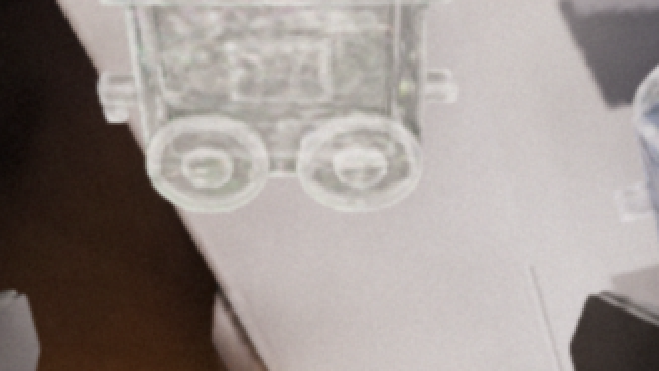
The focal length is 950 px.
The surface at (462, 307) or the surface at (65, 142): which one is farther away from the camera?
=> the surface at (65, 142)
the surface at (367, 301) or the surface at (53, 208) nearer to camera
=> the surface at (367, 301)
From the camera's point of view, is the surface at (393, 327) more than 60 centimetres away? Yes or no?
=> no
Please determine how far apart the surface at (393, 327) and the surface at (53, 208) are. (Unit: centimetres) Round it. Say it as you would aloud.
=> twelve centimetres
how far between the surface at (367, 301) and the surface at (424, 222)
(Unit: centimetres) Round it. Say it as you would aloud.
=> three centimetres
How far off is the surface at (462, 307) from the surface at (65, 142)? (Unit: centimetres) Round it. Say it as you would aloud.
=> sixteen centimetres
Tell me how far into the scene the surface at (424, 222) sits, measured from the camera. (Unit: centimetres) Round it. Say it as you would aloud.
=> twenty-three centimetres
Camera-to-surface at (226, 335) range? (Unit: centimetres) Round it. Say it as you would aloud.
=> twenty-four centimetres
